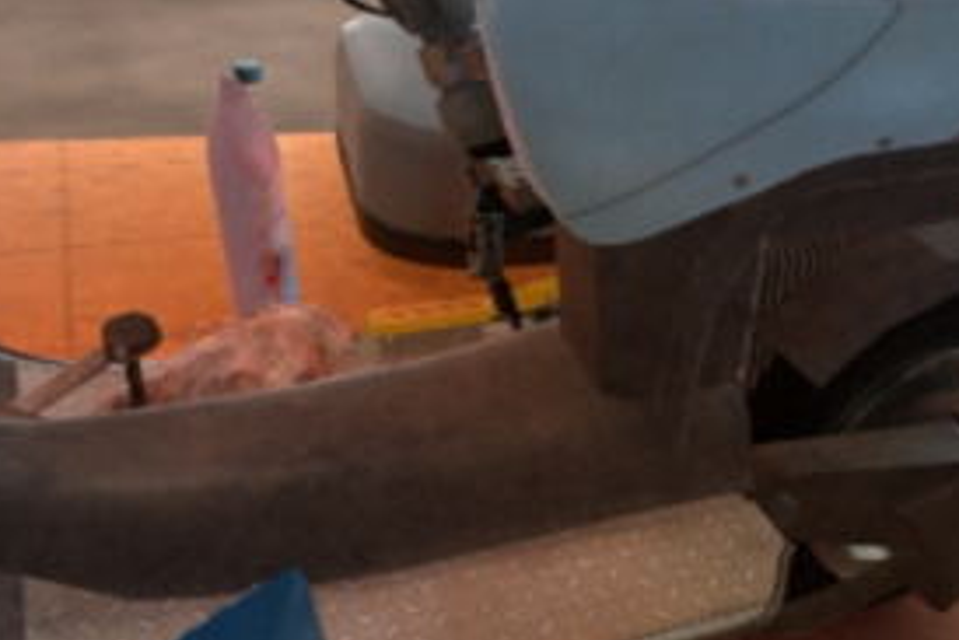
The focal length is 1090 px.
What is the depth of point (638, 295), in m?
0.725
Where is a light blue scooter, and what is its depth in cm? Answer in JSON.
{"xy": [635, 47], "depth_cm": 61.0}
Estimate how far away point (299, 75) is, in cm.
223.6
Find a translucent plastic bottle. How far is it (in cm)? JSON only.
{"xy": [260, 208], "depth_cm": 131.2}
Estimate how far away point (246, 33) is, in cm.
243.1
